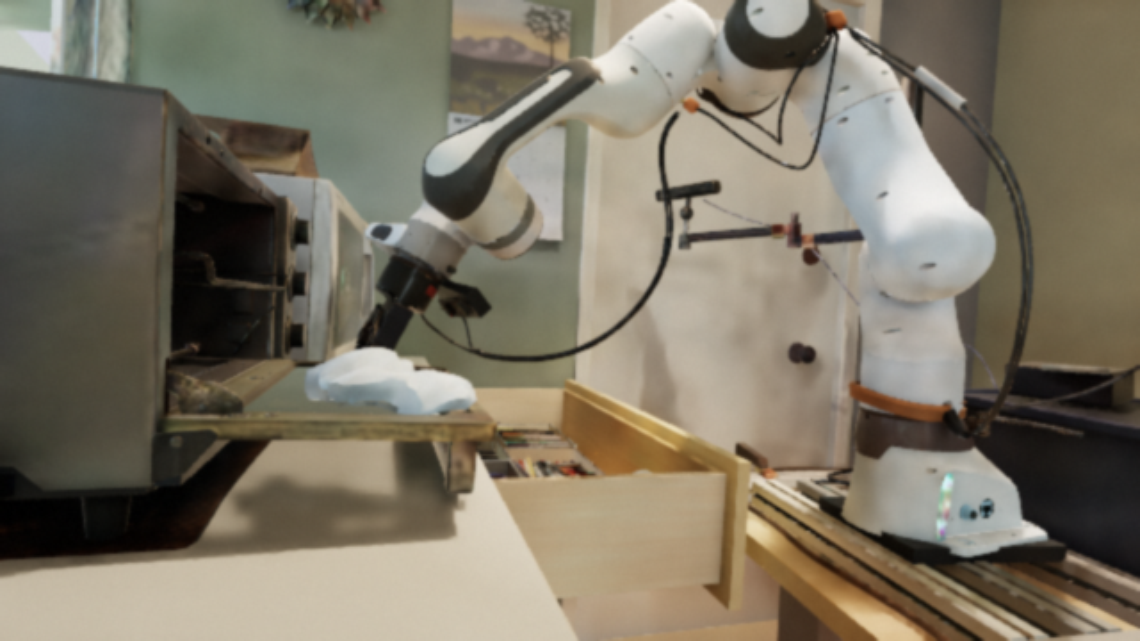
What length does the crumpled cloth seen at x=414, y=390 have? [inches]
~4.9 inches.
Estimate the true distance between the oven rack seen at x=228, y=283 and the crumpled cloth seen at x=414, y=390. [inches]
~5.6 inches.
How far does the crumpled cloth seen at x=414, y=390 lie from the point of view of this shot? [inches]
~15.8 inches.
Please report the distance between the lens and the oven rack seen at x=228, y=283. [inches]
~15.3 inches.
